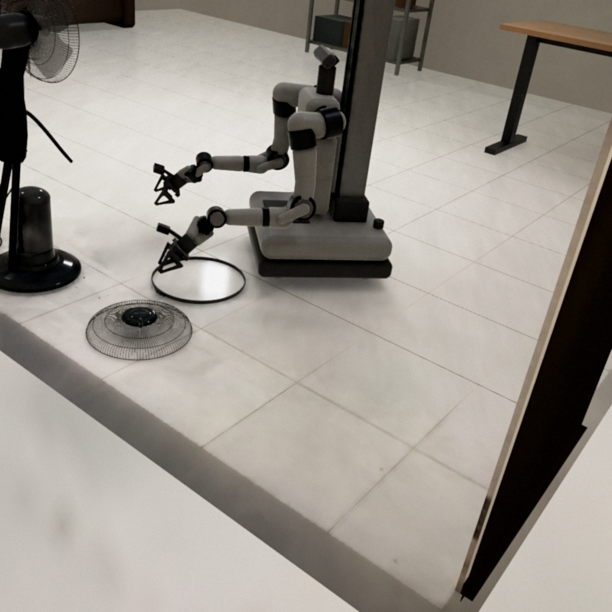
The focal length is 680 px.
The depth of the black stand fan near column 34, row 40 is 6.5ft.
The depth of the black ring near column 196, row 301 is 7.4ft.
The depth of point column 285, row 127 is 8.3ft.
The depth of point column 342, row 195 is 8.1ft.
